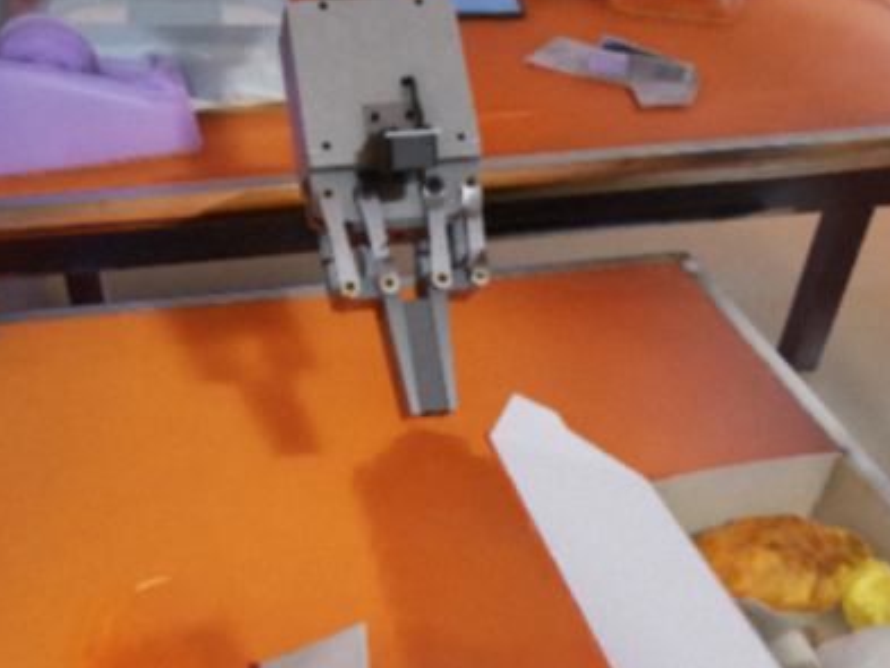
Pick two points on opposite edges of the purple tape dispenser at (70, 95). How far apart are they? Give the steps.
Real size ≈ 11.6 cm
Edges: (59, 16), (80, 165)
Apparent size = √((80 - 59)² + (165 - 16)²) = 150 px
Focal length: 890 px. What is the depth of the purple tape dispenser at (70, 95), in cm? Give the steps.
Depth = focal length × real size / apparent size = 890 × 11.6 / 150 = 68.8 cm
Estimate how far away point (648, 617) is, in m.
0.377
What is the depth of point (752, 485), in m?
0.496
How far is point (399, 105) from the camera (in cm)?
44.7
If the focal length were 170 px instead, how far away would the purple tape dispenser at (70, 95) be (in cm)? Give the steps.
Depth = focal length × real size / apparent size = 170 × 11.6 / 150 = 13.1 cm
